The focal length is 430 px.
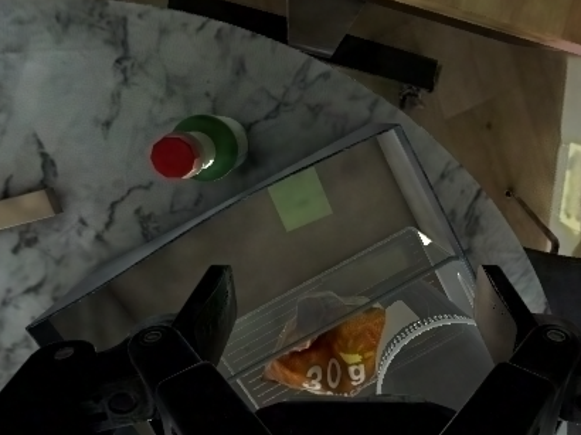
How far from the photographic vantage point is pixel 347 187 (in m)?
0.43

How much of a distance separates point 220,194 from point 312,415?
359mm

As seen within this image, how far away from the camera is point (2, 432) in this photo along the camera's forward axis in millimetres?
88

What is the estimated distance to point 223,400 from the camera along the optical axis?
0.274ft

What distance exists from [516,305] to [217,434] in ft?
0.28

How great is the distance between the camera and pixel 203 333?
0.412ft

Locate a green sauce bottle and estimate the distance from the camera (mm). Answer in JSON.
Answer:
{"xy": [218, 148], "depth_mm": 312}

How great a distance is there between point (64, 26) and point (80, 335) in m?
0.26

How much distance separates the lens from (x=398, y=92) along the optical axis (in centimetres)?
109.3

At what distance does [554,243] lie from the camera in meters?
0.81

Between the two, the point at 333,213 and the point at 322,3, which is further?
the point at 322,3

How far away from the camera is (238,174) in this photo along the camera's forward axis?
0.43 metres

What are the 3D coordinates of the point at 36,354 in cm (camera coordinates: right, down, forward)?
(-5.8, 3.2, 10.9)

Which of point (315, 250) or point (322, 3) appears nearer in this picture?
point (315, 250)

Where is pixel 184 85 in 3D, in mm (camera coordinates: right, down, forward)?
(-93, -119, 413)

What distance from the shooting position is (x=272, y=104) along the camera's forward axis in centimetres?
41.6

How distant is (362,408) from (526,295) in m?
0.45

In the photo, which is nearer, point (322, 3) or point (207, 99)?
point (207, 99)
